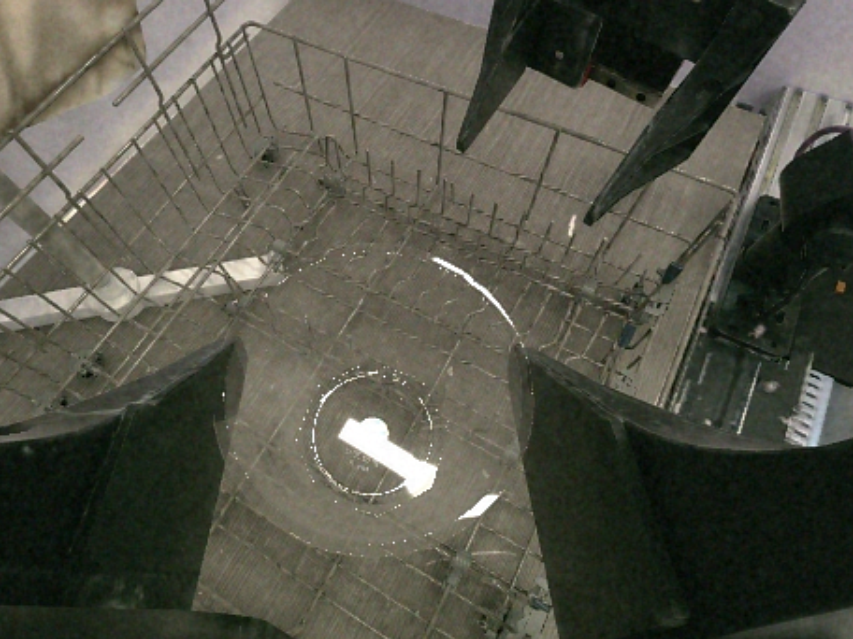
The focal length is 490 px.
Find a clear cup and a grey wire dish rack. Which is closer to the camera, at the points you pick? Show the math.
Clear cup: pixel (360, 413), depth ≈ 20.8 cm
Grey wire dish rack: pixel (655, 301), depth ≈ 44.4 cm
Depths: 20.8 < 44.4
Closer: clear cup
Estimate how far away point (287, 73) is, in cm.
72.2
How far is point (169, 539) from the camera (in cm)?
10.1
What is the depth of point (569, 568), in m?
0.106
